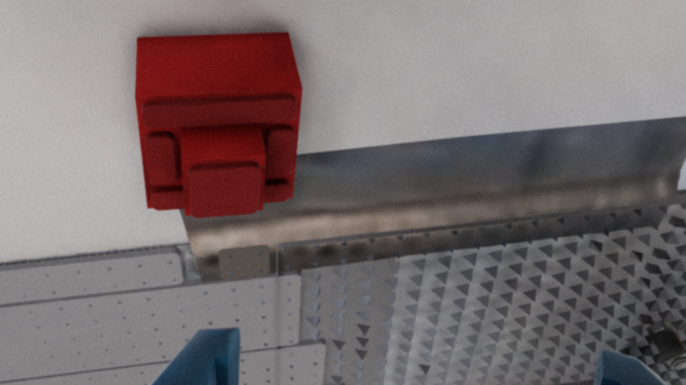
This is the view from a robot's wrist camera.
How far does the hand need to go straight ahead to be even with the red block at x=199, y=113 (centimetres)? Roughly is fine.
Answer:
Looks like 5 centimetres.
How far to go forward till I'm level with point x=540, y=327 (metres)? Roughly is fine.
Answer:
Looks like 0.11 metres.
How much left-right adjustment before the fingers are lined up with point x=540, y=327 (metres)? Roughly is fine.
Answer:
It comes to 0.08 metres to the right.
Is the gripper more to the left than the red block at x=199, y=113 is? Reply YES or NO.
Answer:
NO
